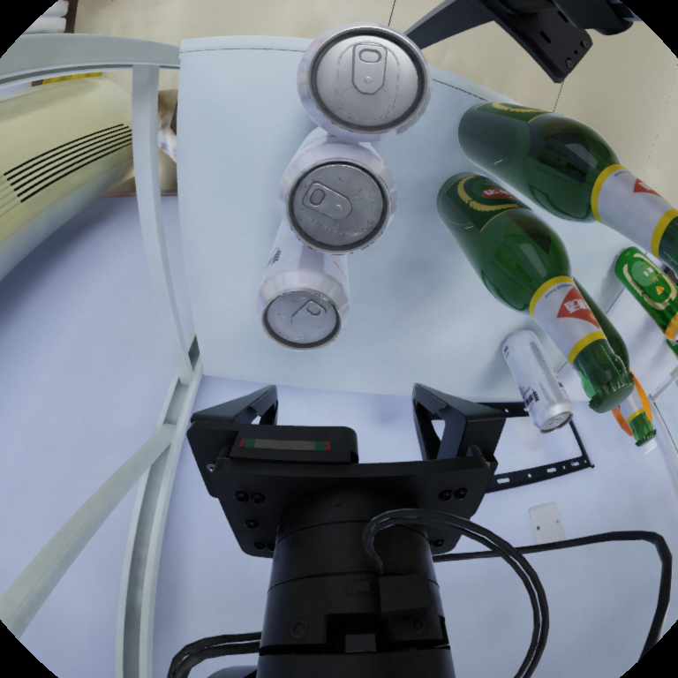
Tell me the depth offset from the white can at (365, 65) to the surface at (37, 229). Tell me briefly. -> Looks like 39.2 centimeters.
Is the surface at (365, 92) farther from the camera than the rack at (137, 603)? -> no
Quick one: depth of the green beer bottle at (508, 242)? Tell me briefly. -> Roughly 17.6 centimeters.
